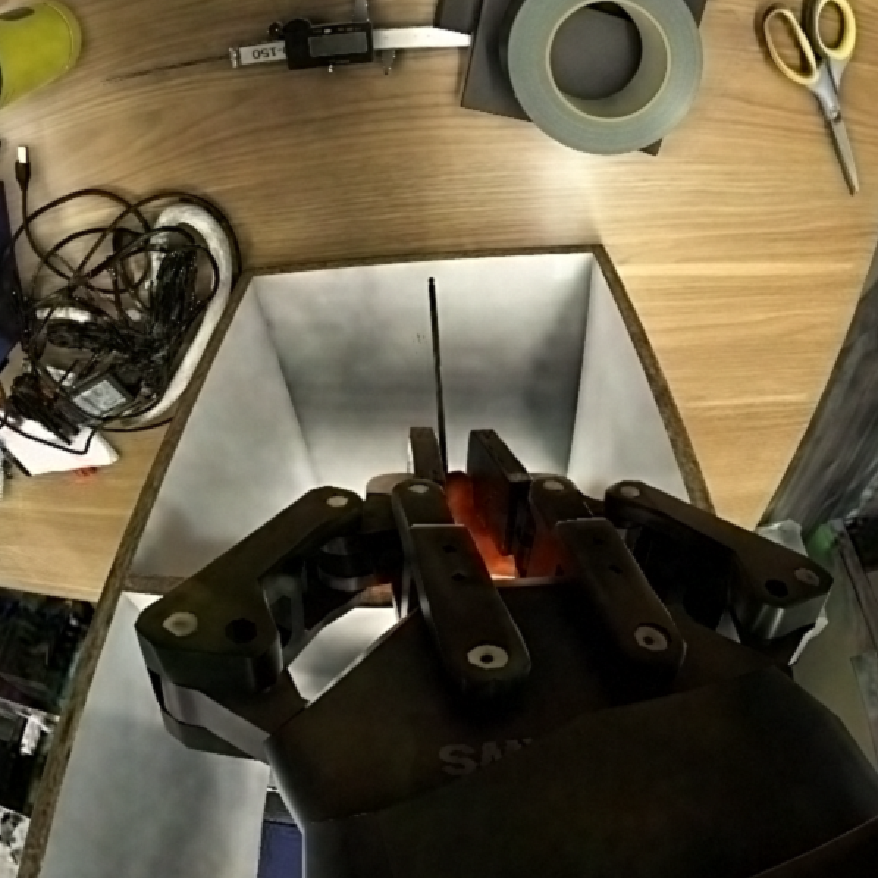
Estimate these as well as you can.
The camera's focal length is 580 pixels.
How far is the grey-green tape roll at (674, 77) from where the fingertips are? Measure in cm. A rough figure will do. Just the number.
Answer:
29
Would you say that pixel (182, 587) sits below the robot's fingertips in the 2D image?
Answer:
yes
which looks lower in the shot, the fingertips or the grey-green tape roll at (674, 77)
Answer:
the fingertips
